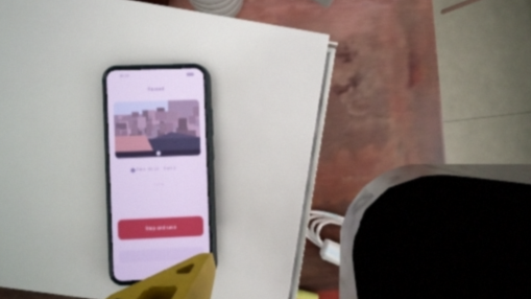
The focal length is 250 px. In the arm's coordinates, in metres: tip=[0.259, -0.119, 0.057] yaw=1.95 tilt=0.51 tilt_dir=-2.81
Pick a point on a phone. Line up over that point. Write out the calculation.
Phone: pixel (172, 208)
Spot straight below the gripper: (301, 209)
Offset right in the picture: about -0.093 m
Offset up in the picture: about 0.004 m
Picture right, in the arm's axes = (cos(yaw), sin(yaw)) = (cos(1.95), sin(1.95)) = (-0.370, 0.929)
Picture up, in the arm's axes = (-sin(yaw), cos(yaw)) = (-0.929, -0.370)
Move = offset right * picture right + offset up * picture up = -0.093 * (-0.370, 0.929) + 0.004 * (-0.929, -0.370) = (0.031, -0.088) m
Target = tip + move = (0.259, -0.119) + (0.031, -0.088) = (0.290, -0.207) m
Length of the move = sqrt(0.031^2 + (-0.088)^2) = 0.093 m
Lined up to begin with (within 0.02 m)? 0.093 >= 0.02, so no
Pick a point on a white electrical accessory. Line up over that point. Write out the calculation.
White electrical accessory: pixel (330, 249)
Spot straight below the gripper: (301, 209)
Offset right in the picture: about 0.046 m
Offset up in the picture: about -0.076 m
Picture right, in the arm's axes = (cos(yaw), sin(yaw)) = (cos(1.95), sin(1.95)) = (-0.370, 0.929)
Picture up, in the arm's axes = (-sin(yaw), cos(yaw)) = (-0.929, -0.370)
Move = offset right * picture right + offset up * picture up = 0.046 * (-0.370, 0.929) + (-0.076) * (-0.929, -0.370) = (0.054, 0.071) m
Target = tip + move = (0.259, -0.119) + (0.054, 0.071) = (0.313, -0.048) m
Length of the move = sqrt(0.054^2 + 0.071^2) = 0.089 m
Lined up to begin with (within 0.02 m)? 0.089 >= 0.02, so no
